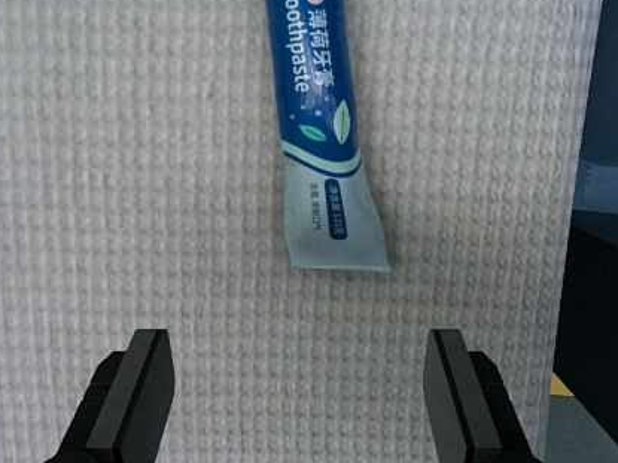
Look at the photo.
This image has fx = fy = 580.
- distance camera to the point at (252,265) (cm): 31
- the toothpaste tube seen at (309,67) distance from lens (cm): 25
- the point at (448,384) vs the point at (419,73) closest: point at (448,384)
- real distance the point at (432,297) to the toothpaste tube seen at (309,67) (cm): 14
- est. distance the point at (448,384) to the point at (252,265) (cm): 20
